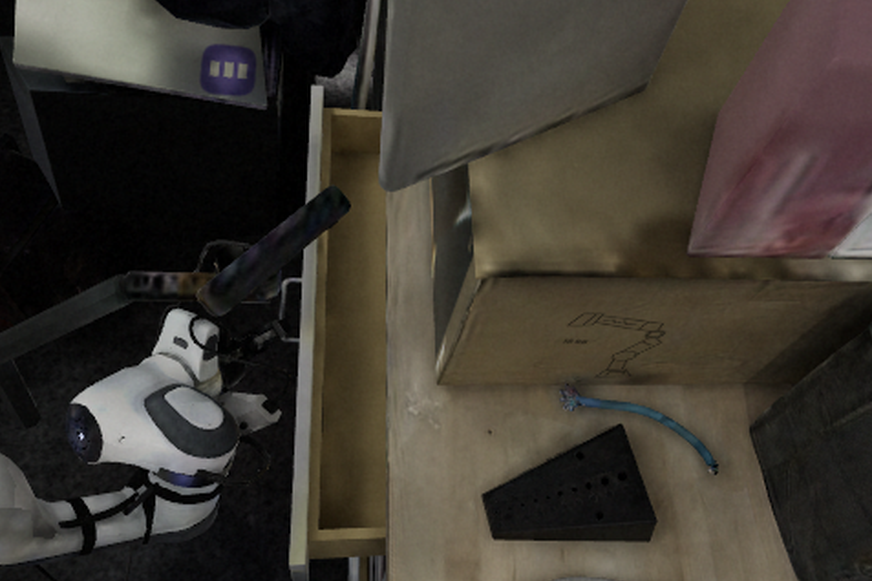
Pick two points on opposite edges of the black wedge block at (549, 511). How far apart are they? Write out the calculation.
Actual span ≈ 19.7 cm
Edges: (491, 533), (643, 478)
Apparent span = √((643 - 491)² + (533 - 478)²) = 162 px
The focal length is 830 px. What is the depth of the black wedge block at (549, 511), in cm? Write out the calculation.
Distance = focal length × actual span / apparent span = 830 × 19.7 / 162 = 100.9 cm
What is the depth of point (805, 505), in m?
1.019
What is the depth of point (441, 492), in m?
1.012
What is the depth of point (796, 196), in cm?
75.8
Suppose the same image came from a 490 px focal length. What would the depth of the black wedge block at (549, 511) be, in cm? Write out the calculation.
Distance = focal length × actual span / apparent span = 490 × 19.7 / 162 = 59.6 cm
